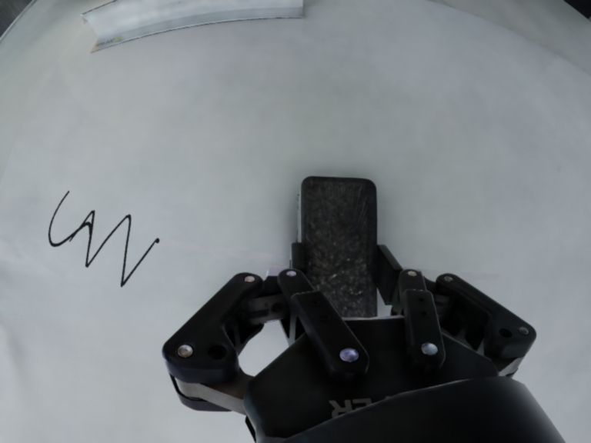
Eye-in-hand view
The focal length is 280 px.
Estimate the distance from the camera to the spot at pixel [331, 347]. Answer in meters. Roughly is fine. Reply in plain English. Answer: The camera's distance to the spot at pixel [331, 347] comes out to 0.07 m.
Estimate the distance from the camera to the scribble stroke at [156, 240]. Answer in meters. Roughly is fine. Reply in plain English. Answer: The camera's distance to the scribble stroke at [156, 240] comes out to 0.20 m.
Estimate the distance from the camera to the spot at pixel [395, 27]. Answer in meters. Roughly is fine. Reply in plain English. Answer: The camera's distance to the spot at pixel [395, 27] comes out to 0.26 m.
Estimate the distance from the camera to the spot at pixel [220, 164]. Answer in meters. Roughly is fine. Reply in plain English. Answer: The camera's distance to the spot at pixel [220, 164] comes out to 0.21 m.
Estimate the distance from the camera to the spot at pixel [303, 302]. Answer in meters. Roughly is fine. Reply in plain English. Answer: The camera's distance to the spot at pixel [303, 302] comes out to 0.09 m.
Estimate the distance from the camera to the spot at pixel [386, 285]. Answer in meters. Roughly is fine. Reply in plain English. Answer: The camera's distance to the spot at pixel [386, 285] comes out to 0.14 m.
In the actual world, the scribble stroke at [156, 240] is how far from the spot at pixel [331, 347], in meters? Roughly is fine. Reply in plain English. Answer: The distance separating the scribble stroke at [156, 240] and the spot at pixel [331, 347] is roughly 0.17 m.
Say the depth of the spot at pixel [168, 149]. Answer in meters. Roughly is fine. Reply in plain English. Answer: Seen from the camera, the spot at pixel [168, 149] lies at a depth of 0.22 m.
